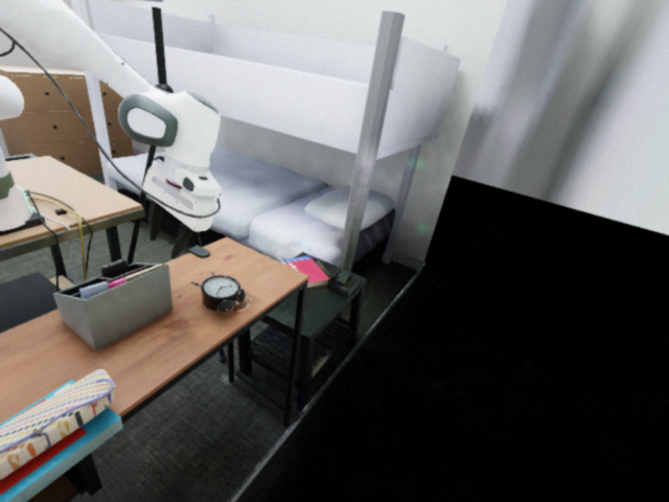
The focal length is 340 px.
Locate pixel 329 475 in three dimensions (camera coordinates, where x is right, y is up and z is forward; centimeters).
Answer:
(-1.8, -83.5, 127.5)

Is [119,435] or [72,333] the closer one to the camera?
[72,333]

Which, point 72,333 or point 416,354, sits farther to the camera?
point 416,354

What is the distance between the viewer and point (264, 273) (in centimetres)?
103.6

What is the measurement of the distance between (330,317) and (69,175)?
116.5cm

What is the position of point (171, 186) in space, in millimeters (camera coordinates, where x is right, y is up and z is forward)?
(-342, 135, 721)

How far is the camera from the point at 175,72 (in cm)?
184.8

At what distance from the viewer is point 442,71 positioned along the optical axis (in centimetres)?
177.3

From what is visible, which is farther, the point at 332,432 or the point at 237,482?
the point at 332,432

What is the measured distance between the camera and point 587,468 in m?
1.452

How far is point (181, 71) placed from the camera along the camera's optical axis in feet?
5.979

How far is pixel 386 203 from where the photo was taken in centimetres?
225.5

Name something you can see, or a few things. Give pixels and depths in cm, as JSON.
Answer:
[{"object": "grey box", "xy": [136, 299], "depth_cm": 73.8}, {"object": "black alarm clock", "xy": [222, 299], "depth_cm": 83.3}, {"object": "patterned pouch", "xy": [29, 443], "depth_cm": 47.0}]

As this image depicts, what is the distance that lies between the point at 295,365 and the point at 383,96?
3.452ft

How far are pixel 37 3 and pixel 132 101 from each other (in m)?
0.189

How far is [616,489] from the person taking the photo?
4.548 ft

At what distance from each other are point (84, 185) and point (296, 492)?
1.363 m

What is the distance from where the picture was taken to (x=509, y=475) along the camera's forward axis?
1.375 meters
